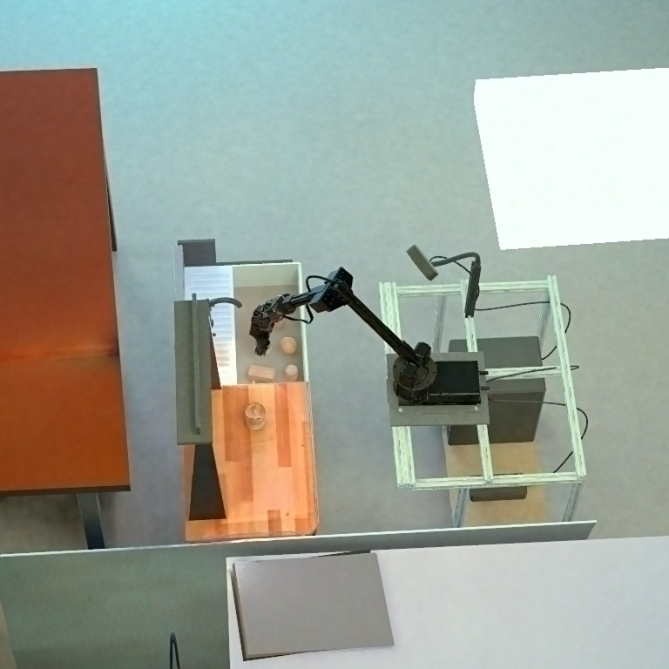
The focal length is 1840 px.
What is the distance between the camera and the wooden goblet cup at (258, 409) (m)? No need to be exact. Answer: Approx. 4.2 m.
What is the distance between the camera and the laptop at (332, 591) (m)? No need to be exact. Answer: Approx. 3.8 m.
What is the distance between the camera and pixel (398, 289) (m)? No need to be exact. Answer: Approx. 4.4 m.
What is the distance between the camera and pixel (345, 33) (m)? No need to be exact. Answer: Approx. 5.6 m.
